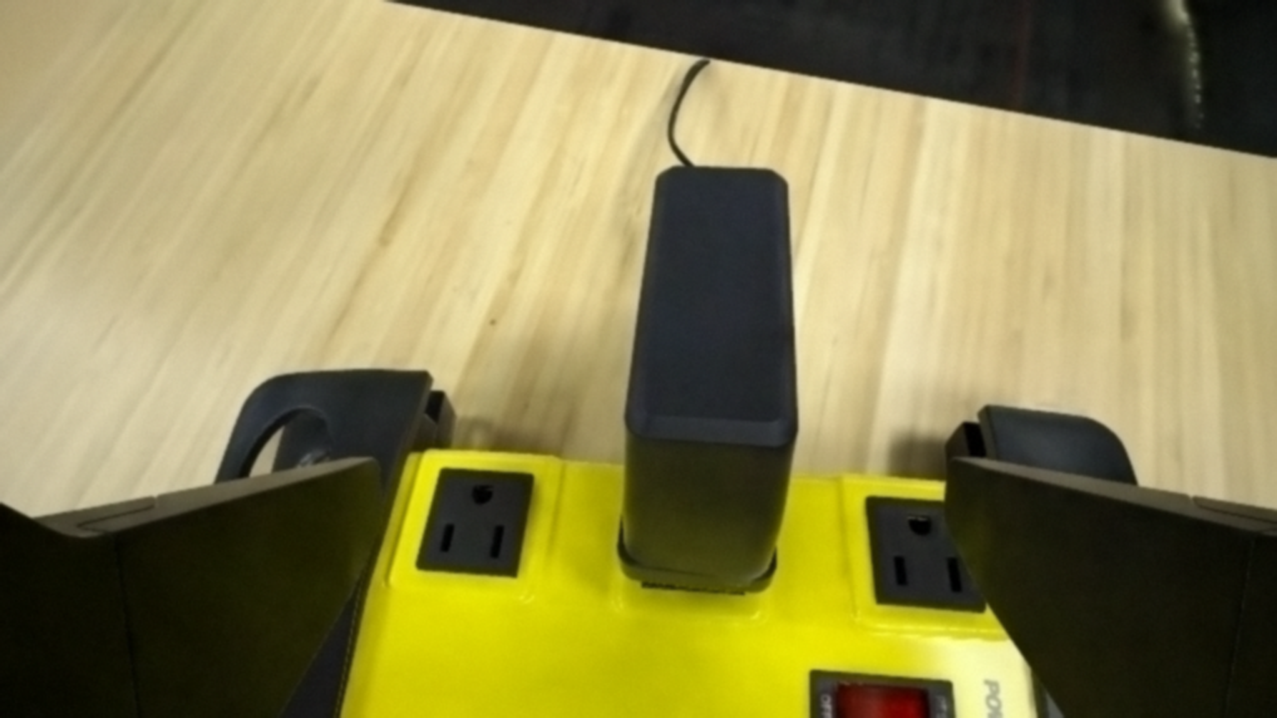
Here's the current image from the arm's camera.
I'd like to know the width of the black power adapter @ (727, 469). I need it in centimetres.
2.9 centimetres
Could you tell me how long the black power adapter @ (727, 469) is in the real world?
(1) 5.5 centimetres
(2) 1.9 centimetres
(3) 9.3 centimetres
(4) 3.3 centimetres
3
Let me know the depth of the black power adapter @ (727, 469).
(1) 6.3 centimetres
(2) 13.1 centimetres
2
